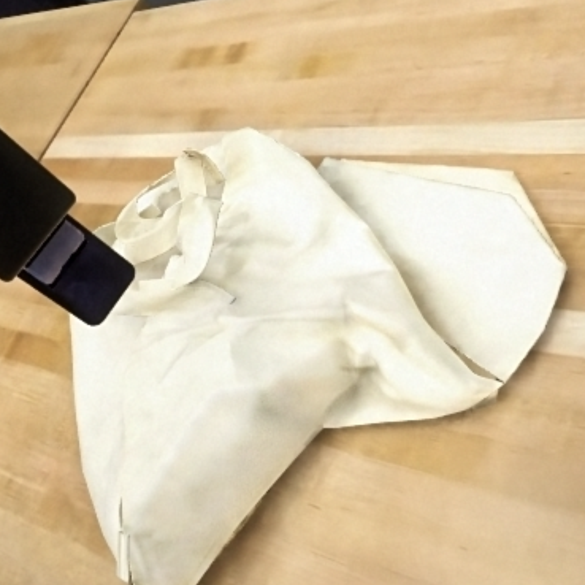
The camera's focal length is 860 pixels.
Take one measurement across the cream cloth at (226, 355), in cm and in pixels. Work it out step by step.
Actual size: about 33.1 cm
Edge pixels: (81, 457), (495, 168)
Size in pixels = sqrt((495 - 81)^2 + (457 - 168)^2) = 505 px
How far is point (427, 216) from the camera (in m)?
0.55
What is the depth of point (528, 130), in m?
0.55
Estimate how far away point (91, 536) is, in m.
0.56
